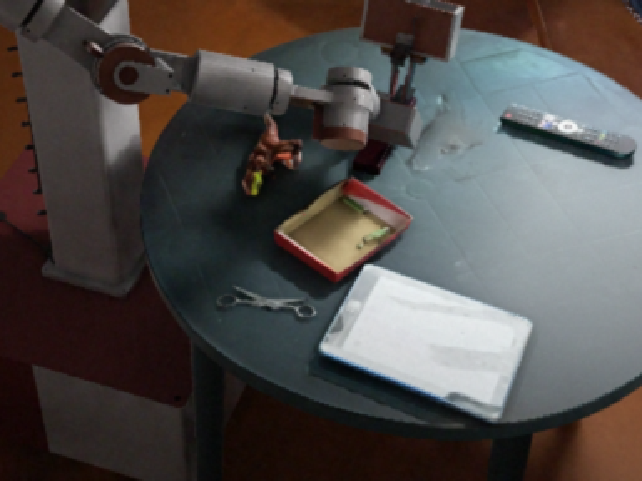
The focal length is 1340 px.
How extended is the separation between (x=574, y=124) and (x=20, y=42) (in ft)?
2.960

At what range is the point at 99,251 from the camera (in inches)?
95.63

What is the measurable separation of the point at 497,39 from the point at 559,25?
1287 mm

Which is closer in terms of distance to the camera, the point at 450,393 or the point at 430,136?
the point at 450,393

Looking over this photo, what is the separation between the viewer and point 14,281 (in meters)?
2.497

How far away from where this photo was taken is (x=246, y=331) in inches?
74.40

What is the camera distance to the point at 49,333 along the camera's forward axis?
7.899 feet

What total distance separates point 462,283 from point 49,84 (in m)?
0.753

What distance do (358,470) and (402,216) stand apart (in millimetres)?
724

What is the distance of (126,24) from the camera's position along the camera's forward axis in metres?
2.199

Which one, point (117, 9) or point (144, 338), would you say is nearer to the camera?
point (117, 9)

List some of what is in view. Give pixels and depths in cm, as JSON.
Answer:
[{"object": "silver scissors", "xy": [258, 303], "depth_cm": 192.5}, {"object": "remote control", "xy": [611, 149], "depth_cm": 215.2}, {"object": "brown toy dinosaur", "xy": [261, 152], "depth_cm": 212.7}, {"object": "white rectangular slab", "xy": [442, 328], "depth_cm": 187.7}, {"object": "round stool", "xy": [547, 45], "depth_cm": 334.2}]

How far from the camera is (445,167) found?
2145mm

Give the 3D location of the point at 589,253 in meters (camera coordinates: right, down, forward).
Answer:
(0.402, 0.019, 2.014)

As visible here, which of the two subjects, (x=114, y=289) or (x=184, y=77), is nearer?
(x=184, y=77)

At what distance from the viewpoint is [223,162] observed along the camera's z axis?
2.143 m

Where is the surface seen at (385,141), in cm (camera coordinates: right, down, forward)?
(9.9, -15.4, 207.4)

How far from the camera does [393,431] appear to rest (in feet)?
5.910
